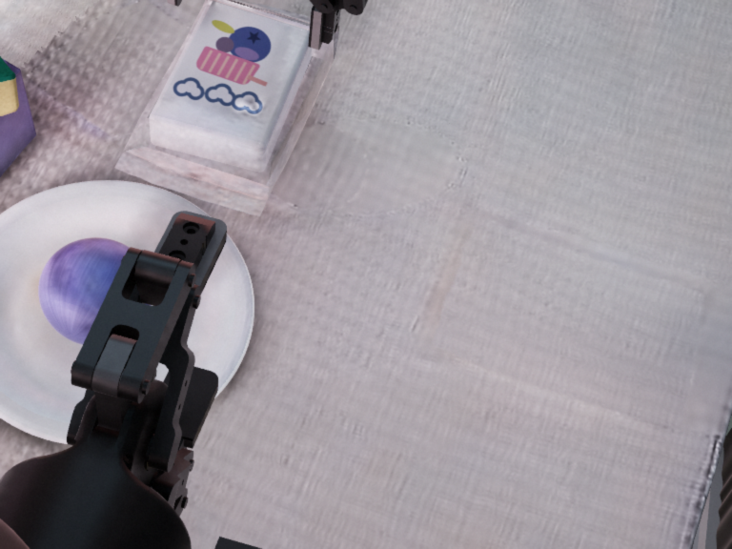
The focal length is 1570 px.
Quick one: depth of the spot at pixel (209, 469)?
A) 100.5 inches
B) 58.8 inches
C) 34.4 inches
D) 171.7 inches
C) 34.4 inches
How far does the camera sit from the white packet near (243, 113)?
A) 81.4 inches
B) 38.1 inches
C) 55.7 inches
D) 119.0 inches
B) 38.1 inches
How far does the white packet near (243, 113) sit from the spot at pixel (109, 270)?
A) 11.1 inches
B) 20.1 inches
C) 6.1 inches
C) 6.1 inches
